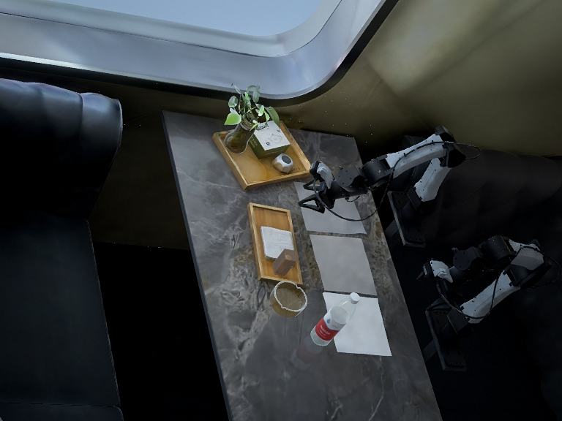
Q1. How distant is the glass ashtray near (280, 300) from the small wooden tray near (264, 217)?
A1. ~0.3 metres

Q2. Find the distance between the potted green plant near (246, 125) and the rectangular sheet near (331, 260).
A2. Around 0.5 metres, point to point.

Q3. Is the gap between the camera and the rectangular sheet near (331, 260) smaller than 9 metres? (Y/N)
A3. Y.

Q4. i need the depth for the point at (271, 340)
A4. 4.3 metres.

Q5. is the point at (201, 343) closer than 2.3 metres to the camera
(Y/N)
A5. N.

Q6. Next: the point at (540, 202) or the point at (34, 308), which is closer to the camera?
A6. Pretty sure it's the point at (34, 308).

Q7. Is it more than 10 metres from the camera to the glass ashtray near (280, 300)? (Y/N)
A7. N.

